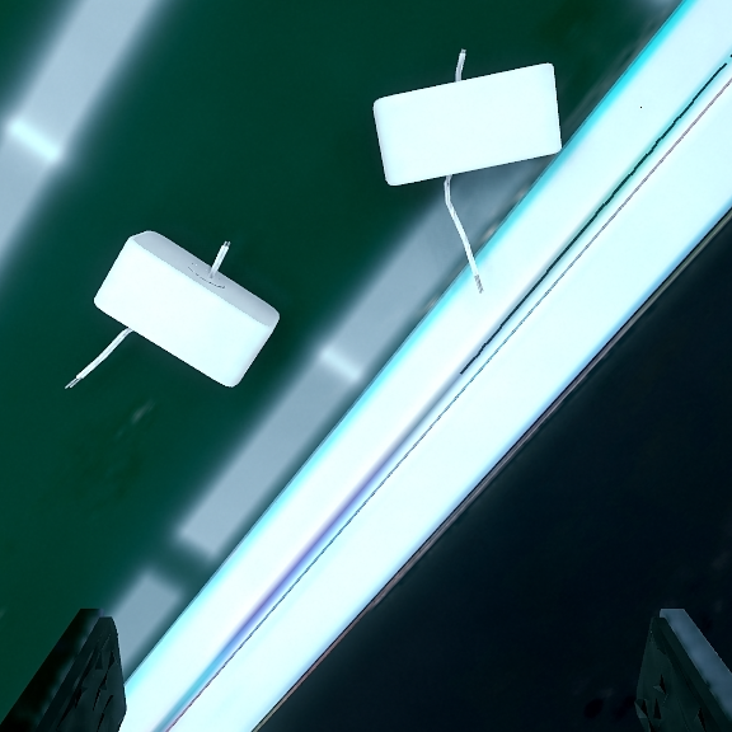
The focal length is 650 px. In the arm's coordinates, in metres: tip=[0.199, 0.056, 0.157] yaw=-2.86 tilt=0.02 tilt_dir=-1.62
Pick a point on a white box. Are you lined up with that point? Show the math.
White box: at (167, 315)
Going straight down, the gripper lands at: (375, 484)
Gap right in the image ≈ -0.048 m
Gap up in the image ≈ 0.053 m
Image right, in the arm's axes = (cos(yaw), sin(yaw)) = (cos(-2.86), sin(-2.86)) = (-0.961, -0.278)
Image up, in the arm's axes = (-sin(yaw), cos(yaw)) = (0.278, -0.961)
Move = gap right · image right + gap up · image up = -0.048 · (-0.961, -0.278) + 0.053 · (0.278, -0.961) = (0.061, -0.038) m
Target = tip + move = (0.199, 0.056) + (0.061, -0.038) = (0.260, 0.018) m
Distance to move = √(0.061² + (-0.038)²) = 0.072 m
Lined up (within 0.02 m)? 0.072 ≥ 0.02, so no
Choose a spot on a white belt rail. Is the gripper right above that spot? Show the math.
White belt rail: at (351, 451)
Going straight down, the gripper lands at: (375, 484)
Gap right in the image ≈ -0.006 m
Gap up in the image ≈ 0.010 m
Image right, in the arm's axes = (cos(yaw), sin(yaw)) = (cos(-2.86), sin(-2.86)) = (-0.961, -0.278)
Image up, in the arm's axes = (-sin(yaw), cos(yaw)) = (0.278, -0.961)
Move = gap right · image right + gap up · image up = -0.006 · (-0.961, -0.278) + 0.010 · (0.278, -0.961) = (0.009, -0.008) m
Target = tip + move = (0.199, 0.056) + (0.009, -0.008) = (0.208, 0.048) m
Distance to move = √(0.009² + (-0.008)²) = 0.012 m
Lined up (within 0.02 m)? 0.012 < 0.02, so yes
